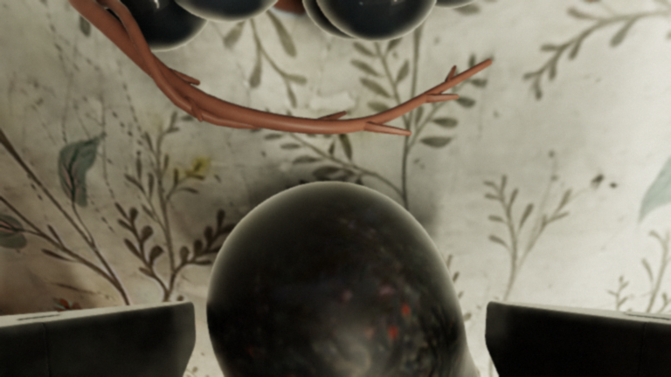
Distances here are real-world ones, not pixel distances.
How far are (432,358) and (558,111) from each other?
0.06 meters

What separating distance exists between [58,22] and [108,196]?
0.05 meters

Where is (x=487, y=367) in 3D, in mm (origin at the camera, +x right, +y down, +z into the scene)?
(49, 58, 167)

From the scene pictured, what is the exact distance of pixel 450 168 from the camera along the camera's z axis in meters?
0.13

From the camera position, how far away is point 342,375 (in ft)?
0.30

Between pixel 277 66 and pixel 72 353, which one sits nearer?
pixel 72 353

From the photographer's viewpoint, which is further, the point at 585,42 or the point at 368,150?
the point at 368,150

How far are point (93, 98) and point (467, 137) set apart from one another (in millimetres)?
93

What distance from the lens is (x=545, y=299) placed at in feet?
0.48

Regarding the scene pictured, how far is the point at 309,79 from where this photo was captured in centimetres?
12.0

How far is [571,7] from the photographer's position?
104 millimetres

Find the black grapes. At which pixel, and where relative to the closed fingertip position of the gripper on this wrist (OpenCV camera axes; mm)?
(148, 28), offset (-26, -51, -50)

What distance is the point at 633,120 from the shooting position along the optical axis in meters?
0.12

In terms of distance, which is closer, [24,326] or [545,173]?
[24,326]

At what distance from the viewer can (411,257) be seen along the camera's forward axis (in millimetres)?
100

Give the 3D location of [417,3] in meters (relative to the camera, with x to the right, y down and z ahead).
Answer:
(0.011, -0.025, 0.071)

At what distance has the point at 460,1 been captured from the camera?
3.41 inches

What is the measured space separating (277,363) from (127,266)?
89 mm
